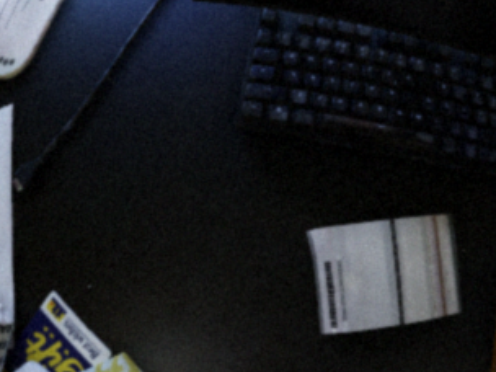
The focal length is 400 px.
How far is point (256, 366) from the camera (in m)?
0.354
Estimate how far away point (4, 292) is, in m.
0.355
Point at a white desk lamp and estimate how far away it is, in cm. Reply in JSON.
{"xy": [0, 13], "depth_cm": 40.1}
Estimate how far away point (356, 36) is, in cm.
36.0
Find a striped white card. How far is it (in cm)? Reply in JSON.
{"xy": [363, 273], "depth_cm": 36.0}
